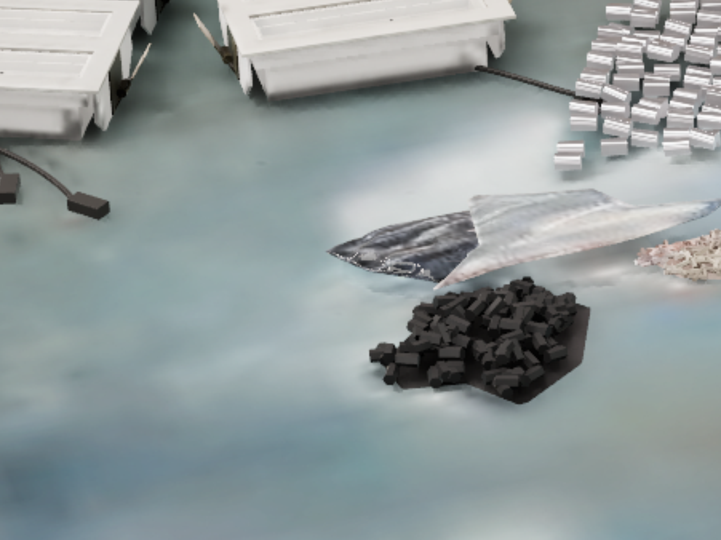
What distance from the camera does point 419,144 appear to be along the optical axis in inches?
82.37

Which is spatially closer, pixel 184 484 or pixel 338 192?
pixel 184 484

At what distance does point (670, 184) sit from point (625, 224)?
82 mm

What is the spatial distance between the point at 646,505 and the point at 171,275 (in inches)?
12.43

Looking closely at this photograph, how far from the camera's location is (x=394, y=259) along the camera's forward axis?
1959 mm

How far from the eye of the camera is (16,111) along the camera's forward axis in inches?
82.88

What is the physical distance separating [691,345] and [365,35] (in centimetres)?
30.9

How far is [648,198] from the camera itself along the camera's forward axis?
203.3cm

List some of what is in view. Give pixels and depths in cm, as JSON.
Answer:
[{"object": "white light housing", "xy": [301, 39], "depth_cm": 211.8}]

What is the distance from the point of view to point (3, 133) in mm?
2114

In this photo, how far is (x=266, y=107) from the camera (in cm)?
213.4

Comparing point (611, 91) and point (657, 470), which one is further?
point (611, 91)

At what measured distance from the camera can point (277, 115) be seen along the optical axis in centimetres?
212.6

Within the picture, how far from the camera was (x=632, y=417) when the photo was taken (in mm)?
1859

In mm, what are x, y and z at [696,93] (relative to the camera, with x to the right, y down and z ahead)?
(181, -95, 2104)

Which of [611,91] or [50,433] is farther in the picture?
[611,91]

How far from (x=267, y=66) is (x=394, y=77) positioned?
0.07m

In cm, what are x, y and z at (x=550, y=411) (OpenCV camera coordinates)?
(9.1, 6.7, 186.6)
